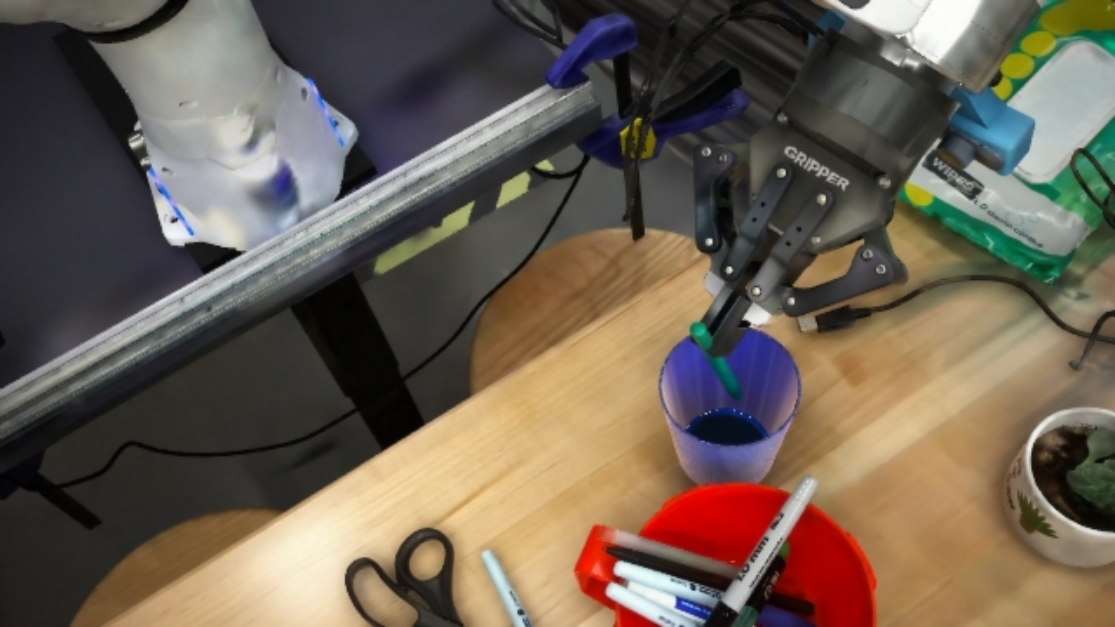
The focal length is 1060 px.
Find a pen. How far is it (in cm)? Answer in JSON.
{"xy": [696, 563], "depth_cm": 59.7}
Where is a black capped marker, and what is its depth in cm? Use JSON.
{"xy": [779, 535], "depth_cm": 57.7}
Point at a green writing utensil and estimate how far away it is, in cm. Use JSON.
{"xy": [702, 338], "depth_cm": 54.8}
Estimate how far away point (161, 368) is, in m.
0.856
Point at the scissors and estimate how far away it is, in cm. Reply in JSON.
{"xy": [429, 591], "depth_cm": 66.1}
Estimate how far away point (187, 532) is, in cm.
105.7
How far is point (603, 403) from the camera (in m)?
0.727
